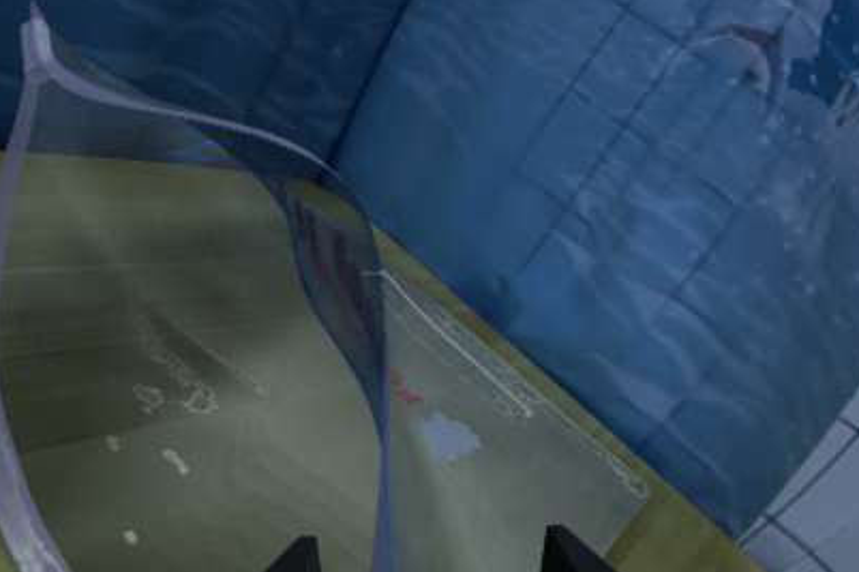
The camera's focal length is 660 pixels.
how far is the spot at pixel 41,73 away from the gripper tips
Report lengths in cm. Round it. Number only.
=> 16
